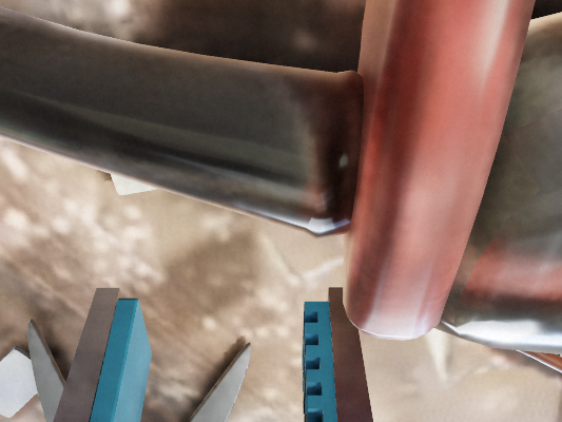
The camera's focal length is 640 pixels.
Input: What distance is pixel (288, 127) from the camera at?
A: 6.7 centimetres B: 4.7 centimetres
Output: A
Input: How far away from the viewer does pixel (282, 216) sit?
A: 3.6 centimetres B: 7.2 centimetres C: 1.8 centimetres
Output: B
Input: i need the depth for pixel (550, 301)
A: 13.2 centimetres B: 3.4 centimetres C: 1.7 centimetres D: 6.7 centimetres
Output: D
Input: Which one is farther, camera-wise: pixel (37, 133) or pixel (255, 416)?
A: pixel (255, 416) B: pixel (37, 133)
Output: A
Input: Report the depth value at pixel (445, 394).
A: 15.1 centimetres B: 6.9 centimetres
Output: A
